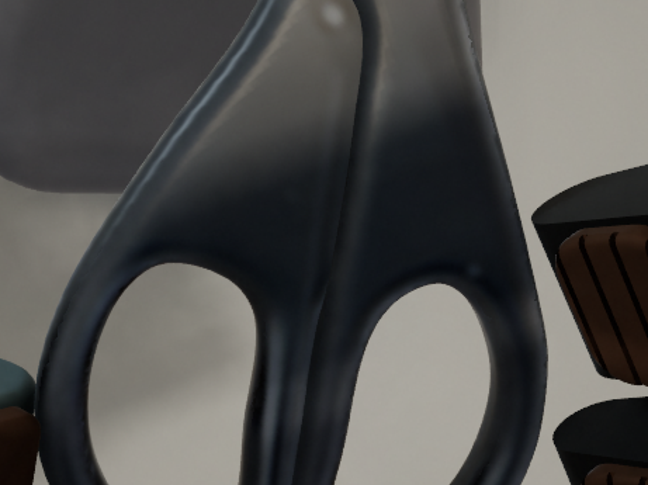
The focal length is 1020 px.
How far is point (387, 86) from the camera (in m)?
0.102
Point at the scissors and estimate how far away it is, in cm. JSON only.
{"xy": [333, 227], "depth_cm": 10.8}
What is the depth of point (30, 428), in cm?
11.0
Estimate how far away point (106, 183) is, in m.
0.303
